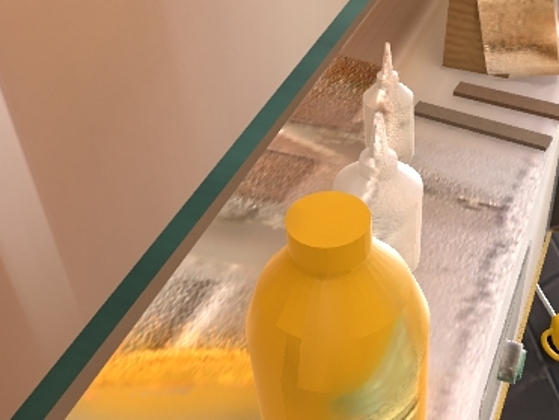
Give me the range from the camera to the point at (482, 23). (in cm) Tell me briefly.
Roughly 64.5 cm.
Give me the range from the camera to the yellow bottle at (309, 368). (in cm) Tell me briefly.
Roughly 32.0 cm.
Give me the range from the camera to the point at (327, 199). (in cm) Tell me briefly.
Roughly 32.2 cm.
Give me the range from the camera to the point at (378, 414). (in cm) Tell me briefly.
Roughly 33.6 cm.
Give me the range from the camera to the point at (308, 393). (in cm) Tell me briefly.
Roughly 32.5 cm.
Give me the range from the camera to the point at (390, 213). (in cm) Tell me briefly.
Roughly 45.5 cm.
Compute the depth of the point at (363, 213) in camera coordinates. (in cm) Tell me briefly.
31.4 cm.
